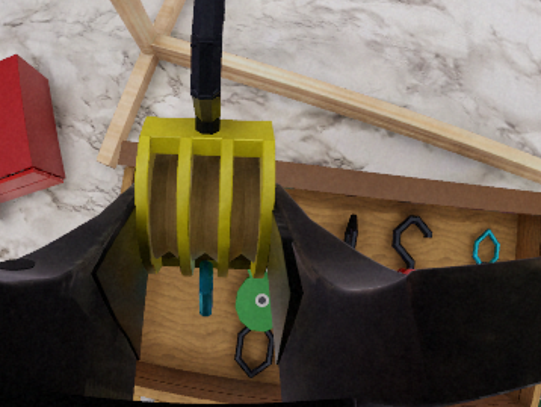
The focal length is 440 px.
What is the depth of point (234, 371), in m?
0.345
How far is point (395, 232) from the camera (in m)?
0.355
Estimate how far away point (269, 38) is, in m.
0.470
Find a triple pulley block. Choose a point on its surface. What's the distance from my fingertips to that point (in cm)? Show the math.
Where the fingertips would meet: pixel (207, 173), depth: about 14.4 cm
Triple pulley block: pixel (188, 223), depth: about 11.8 cm
Forward = object depth - fingertip depth = 11.8 - 14.4 = -2.6 cm
Right of the fingertips: about -0.3 cm
Down from the fingertips: about 1.2 cm
Distance = sqrt(forward^2 + right^2 + down^2) = sqrt((-2.6)^2 + (-0.3)^2 + 1.2^2) = 2.9 cm
